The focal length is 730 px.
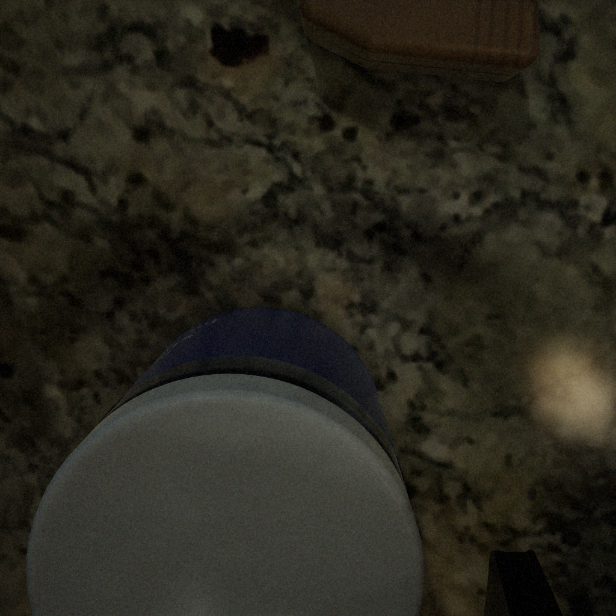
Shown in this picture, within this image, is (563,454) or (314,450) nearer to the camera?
(314,450)

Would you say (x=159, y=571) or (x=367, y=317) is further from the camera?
(x=367, y=317)

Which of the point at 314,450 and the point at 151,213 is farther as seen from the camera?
the point at 151,213

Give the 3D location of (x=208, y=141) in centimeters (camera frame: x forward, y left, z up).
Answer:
(18.8, 2.6, 4.3)

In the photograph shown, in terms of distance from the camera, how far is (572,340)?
0.645ft

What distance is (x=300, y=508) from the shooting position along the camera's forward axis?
116 millimetres

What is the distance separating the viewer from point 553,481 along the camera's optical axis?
0.203 metres

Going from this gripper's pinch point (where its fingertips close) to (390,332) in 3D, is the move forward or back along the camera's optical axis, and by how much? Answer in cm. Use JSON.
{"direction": "forward", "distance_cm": 6.2}

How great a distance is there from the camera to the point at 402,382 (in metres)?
0.198

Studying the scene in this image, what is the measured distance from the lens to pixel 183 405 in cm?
11.3

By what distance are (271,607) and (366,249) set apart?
0.100m

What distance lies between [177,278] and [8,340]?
0.049m

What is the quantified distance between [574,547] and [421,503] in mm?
46

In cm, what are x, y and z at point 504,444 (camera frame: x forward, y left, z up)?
(20.1, -5.4, -3.8)

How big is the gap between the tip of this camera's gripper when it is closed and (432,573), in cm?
9.3

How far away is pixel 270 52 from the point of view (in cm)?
18.4

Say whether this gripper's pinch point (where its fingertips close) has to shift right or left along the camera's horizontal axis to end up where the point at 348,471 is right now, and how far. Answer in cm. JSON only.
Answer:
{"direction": "right", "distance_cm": 2.0}

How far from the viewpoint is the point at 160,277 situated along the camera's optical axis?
0.193 metres

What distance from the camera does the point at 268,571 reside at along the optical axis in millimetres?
118

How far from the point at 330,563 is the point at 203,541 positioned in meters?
0.021

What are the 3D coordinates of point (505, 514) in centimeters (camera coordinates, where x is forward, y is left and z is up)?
(20.5, -5.5, -5.8)

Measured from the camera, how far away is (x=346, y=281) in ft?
0.636

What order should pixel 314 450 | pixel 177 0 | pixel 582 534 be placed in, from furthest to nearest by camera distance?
pixel 582 534 → pixel 177 0 → pixel 314 450

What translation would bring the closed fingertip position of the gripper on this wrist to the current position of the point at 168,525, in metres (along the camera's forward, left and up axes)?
(-0.018, 0.009, 0.009)

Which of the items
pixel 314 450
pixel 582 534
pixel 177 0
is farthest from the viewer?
pixel 582 534

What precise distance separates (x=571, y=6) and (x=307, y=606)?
155 mm
